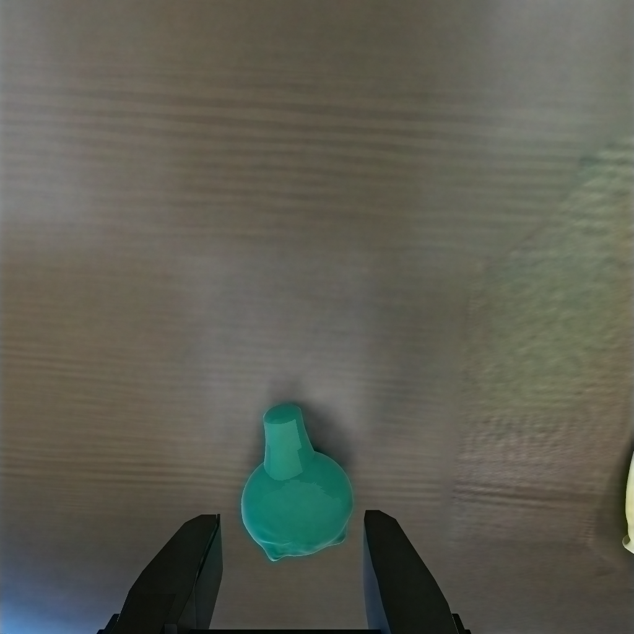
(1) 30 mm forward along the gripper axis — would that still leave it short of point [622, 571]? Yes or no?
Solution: Yes
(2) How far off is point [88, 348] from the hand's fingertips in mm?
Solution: 108
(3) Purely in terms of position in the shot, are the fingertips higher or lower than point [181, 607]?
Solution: Higher
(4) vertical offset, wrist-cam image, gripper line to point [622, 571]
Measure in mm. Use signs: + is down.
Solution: 55
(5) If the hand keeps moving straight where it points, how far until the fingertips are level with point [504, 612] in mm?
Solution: 54
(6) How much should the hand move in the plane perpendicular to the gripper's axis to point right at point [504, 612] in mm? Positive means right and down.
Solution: (114, 91)
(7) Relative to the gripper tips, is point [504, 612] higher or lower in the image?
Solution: Lower
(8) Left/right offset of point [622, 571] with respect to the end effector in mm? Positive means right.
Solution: 168
